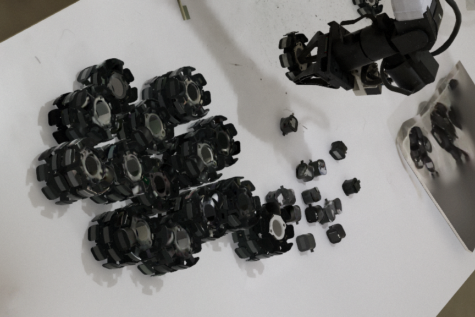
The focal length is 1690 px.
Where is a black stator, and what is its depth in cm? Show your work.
Location: (192, 147)
Edge pixels: (198, 129), (206, 183)
Span in pixels = √((206 − 198)² + (183 − 129)²) = 55 px
Physical span ≈ 8.8 cm
Depth = focal length × physical span ÷ span in pixels = 1690 × 8.8 ÷ 55 = 270.4 cm
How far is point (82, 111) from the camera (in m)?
2.420
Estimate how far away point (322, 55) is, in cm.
272.7
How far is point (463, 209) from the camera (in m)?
3.376
